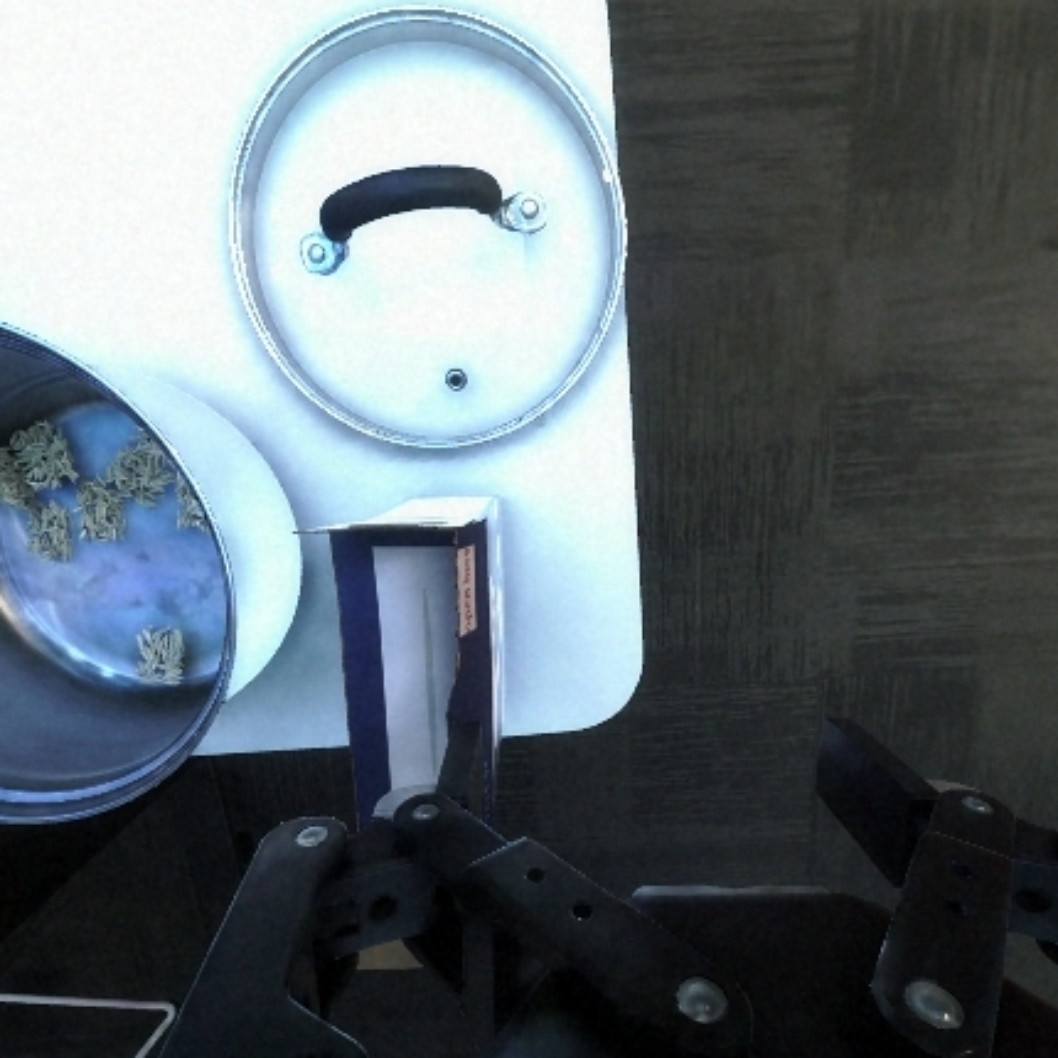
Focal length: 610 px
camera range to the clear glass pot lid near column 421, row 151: 9 inches
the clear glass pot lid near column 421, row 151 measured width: 7 inches
